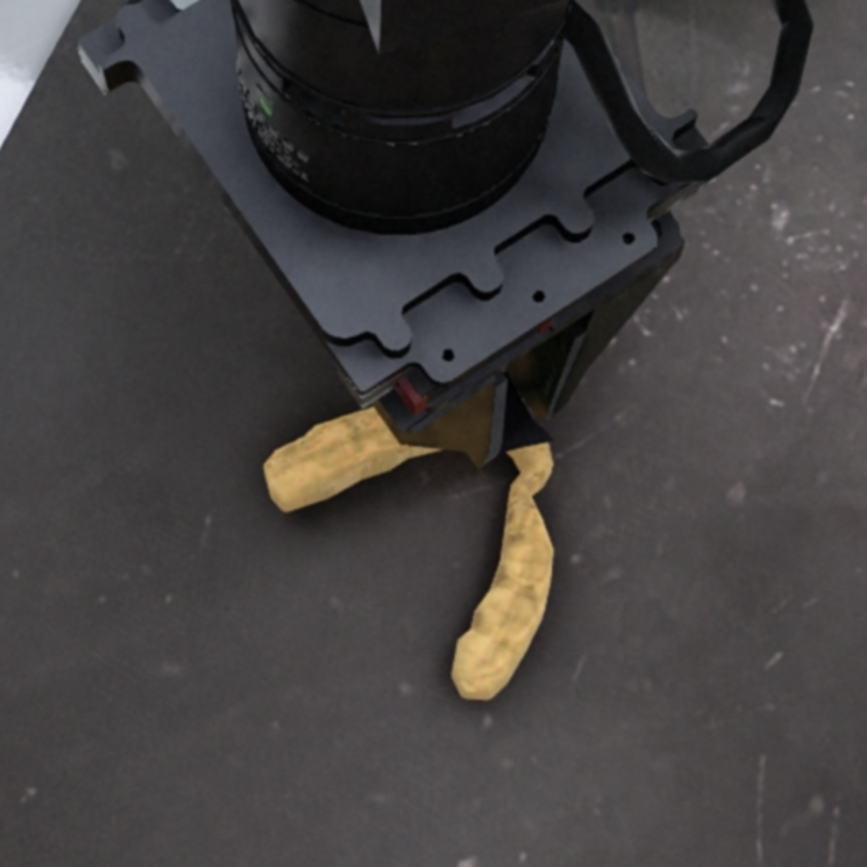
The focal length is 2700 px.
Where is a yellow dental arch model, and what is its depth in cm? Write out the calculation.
Location: (496, 649)
Endpoints: (482, 699), (547, 443)
Span in pixels = sqrt((547 - 482)**2 + (699 - 443)**2) = 264 px
Physical span ~ 5.7 cm
Depth = focal length * physical span / span in pixels = 2700 * 5.7 / 264 = 58.3 cm
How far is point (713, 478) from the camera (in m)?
0.595
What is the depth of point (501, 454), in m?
0.597
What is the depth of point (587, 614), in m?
0.588
